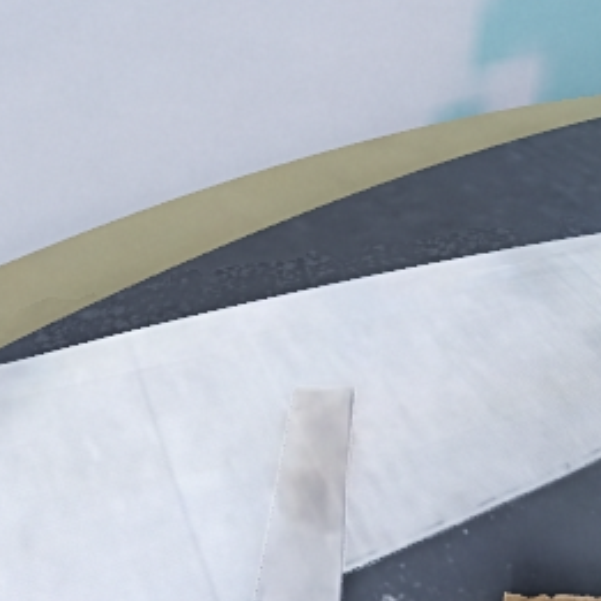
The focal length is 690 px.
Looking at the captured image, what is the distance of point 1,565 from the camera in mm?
285

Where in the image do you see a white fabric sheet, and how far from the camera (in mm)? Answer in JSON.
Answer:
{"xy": [130, 466], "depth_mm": 322}

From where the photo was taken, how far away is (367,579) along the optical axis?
0.925ft

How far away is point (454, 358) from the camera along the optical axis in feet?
1.199

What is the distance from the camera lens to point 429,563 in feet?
0.941

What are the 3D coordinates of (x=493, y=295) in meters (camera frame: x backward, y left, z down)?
(-0.398, -0.114, -0.004)

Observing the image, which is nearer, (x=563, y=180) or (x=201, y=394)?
(x=201, y=394)

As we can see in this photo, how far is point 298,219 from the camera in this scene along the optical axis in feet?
1.486

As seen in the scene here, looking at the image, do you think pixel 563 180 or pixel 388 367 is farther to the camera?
pixel 563 180

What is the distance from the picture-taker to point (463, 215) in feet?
1.499

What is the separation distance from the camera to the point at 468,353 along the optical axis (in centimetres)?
36.8

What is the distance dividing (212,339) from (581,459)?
0.674ft

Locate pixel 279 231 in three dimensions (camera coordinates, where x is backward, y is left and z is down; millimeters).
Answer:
(-445, 13, -45)

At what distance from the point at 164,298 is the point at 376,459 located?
163 mm

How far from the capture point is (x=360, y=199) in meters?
0.469

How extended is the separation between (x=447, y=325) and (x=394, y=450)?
8.9 centimetres
